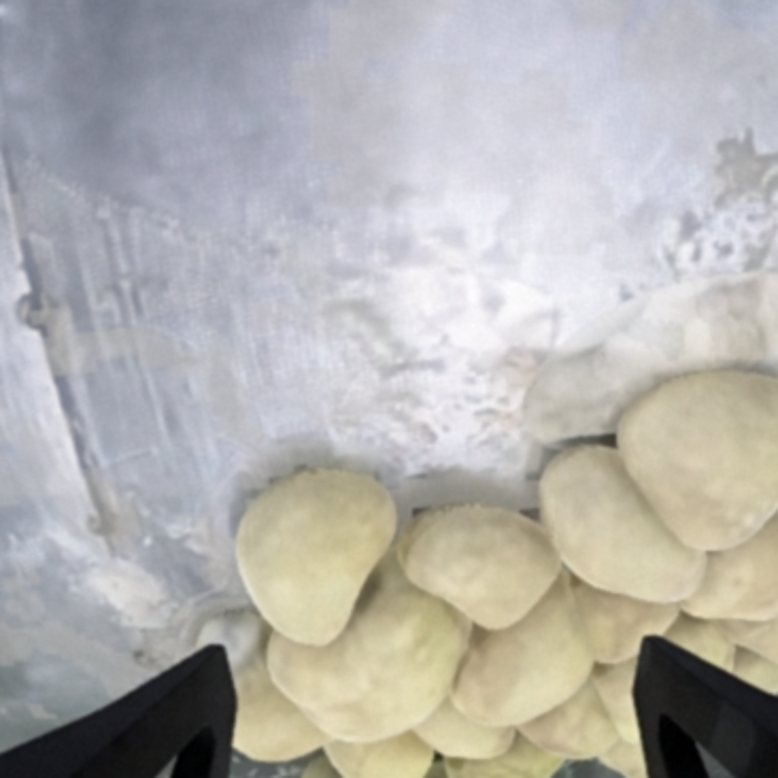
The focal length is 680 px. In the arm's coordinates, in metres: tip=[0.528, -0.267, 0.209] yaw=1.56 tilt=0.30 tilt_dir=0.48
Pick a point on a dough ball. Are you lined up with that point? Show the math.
Dough ball: at (596, 483)
Where the gripper would land: (370, 340)
Error right in the image ≈ 0.070 m
Error up in the image ≈ -0.044 m
Image right, in the arm's axes = (cos(yaw), sin(yaw)) = (cos(1.56), sin(1.56)) = (0.011, 1.000)
Image up, in the arm's axes = (-sin(yaw), cos(yaw)) = (-1.000, 0.011)
Move = error right · image right + error up · image up = 0.070 · (0.011, 1.000) + (-0.044) · (-1.000, 0.011) = (0.045, 0.070) m
Goal = tip + move = (0.528, -0.267) + (0.045, 0.070) = (0.573, -0.197) m
Length of the move = √(0.045² + 0.070²) = 0.083 m
Lined up (within 0.02 m)? 0.083 ≥ 0.02, so no
